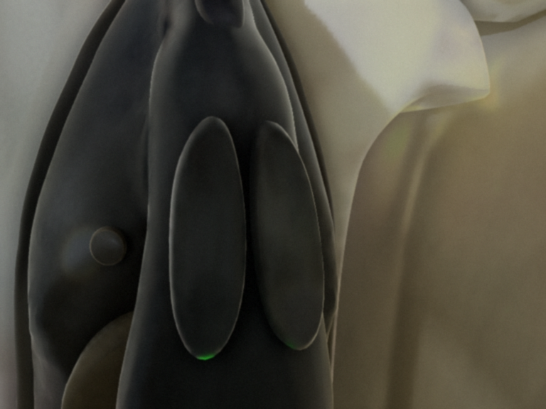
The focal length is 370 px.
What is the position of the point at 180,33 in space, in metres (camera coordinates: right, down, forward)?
(-0.017, -0.032, 0.070)

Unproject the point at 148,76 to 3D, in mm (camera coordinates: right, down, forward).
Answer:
(-33, -34, 98)

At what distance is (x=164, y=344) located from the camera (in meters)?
0.046

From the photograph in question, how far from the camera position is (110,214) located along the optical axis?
9.3 cm

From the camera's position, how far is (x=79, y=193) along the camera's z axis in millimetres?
96

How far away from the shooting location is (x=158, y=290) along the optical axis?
4.9 cm

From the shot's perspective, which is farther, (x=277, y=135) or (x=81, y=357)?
(x=81, y=357)

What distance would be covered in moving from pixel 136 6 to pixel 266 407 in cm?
11.2

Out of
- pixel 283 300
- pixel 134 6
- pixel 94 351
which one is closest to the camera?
pixel 283 300

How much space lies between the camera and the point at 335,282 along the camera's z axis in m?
0.120

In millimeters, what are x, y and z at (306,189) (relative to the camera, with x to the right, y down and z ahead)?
(4, -2, 49)

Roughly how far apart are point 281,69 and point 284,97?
0.199 ft

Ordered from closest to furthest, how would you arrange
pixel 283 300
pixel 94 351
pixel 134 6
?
pixel 283 300
pixel 94 351
pixel 134 6

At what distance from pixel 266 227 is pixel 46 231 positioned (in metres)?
0.079

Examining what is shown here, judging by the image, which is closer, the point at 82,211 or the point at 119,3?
the point at 82,211

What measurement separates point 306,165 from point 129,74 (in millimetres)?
57

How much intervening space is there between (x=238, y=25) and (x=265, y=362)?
0.060m

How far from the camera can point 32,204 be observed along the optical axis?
11.7 cm

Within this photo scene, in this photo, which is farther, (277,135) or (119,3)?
(119,3)

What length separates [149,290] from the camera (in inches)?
1.96

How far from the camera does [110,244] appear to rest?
8.9 centimetres

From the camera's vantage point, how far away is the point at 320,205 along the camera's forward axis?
0.386 feet

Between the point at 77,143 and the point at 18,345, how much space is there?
7.3 cm
